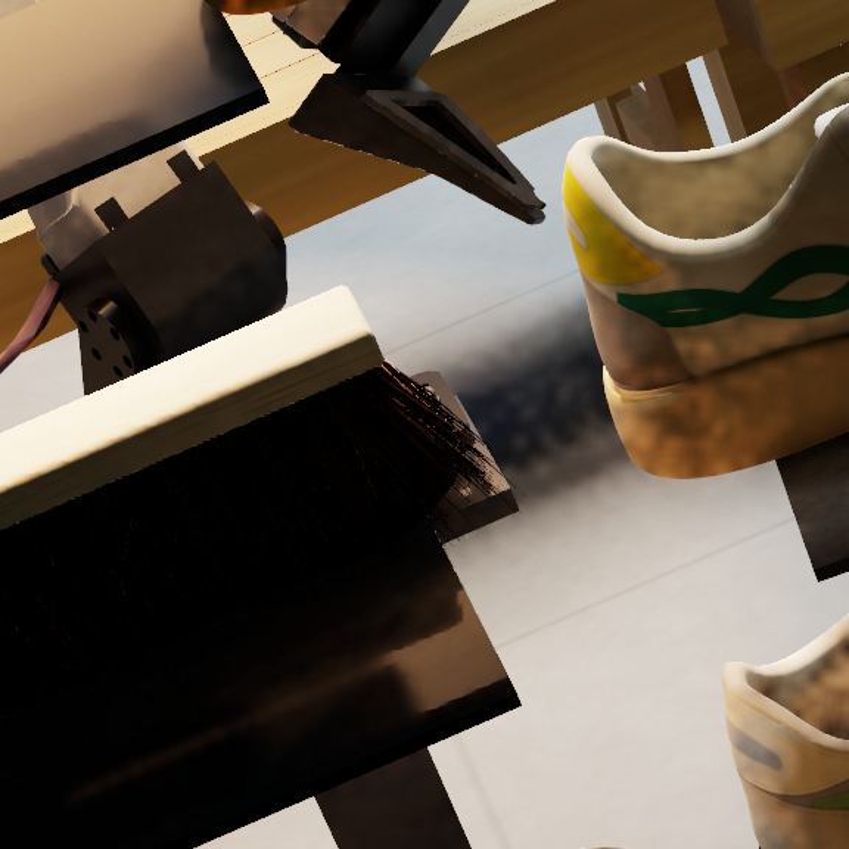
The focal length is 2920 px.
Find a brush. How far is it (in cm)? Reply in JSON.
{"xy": [319, 491], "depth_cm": 76.2}
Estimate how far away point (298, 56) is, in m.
2.453
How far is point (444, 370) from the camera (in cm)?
284.0
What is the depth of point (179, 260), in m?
1.178
